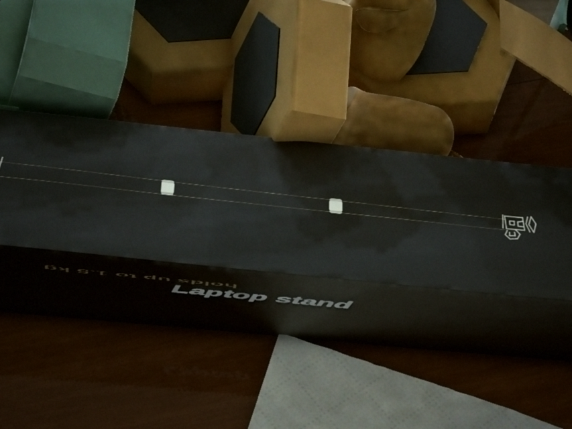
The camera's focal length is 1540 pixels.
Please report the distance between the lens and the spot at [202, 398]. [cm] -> 78.3
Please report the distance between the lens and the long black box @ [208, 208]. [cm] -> 76.7
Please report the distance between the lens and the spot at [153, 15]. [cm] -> 88.2
